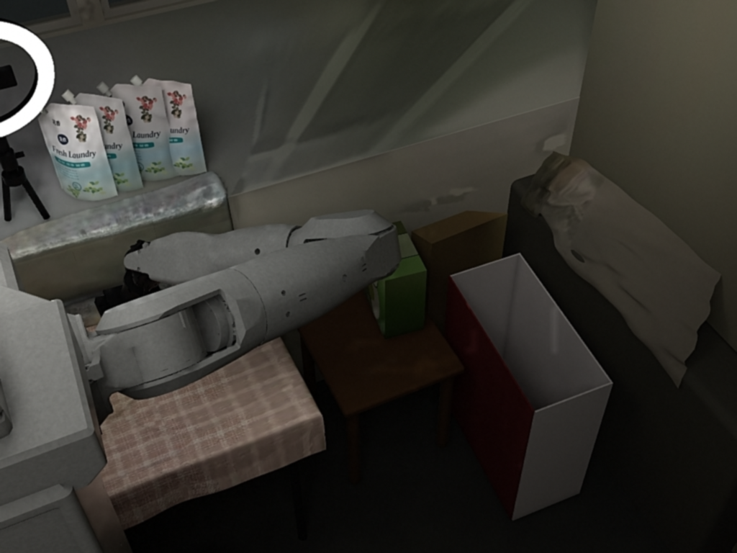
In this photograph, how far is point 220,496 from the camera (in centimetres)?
225.7

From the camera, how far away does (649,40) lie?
73.05 inches

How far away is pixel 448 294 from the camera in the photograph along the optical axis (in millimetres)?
2185

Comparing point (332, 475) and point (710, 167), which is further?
point (332, 475)

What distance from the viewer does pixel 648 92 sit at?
1911mm

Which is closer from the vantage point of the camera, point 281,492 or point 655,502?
point 655,502

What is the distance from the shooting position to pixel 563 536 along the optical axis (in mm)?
2171

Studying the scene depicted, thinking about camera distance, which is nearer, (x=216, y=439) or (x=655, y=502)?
(x=216, y=439)

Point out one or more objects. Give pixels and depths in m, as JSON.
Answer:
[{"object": "refill pouch", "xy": [177, 105], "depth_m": 1.852}, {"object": "small brown stool", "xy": [402, 371], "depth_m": 2.098}, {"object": "ring light", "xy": [29, 110], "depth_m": 1.696}, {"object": "red white storage box", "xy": [517, 409], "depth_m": 1.958}]

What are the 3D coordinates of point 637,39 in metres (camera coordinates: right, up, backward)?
(0.565, 0.498, -1.891)

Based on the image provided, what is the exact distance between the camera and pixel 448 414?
2.24 metres

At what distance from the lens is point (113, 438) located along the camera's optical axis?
1.73 metres

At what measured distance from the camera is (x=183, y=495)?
176.0 centimetres

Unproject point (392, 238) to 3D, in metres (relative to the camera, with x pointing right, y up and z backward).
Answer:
(0.038, 0.059, -1.404)

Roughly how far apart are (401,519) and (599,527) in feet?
1.58

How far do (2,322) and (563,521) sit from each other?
165.5 centimetres

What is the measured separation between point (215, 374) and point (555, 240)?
86.1 centimetres

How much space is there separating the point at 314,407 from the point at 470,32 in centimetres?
114.0
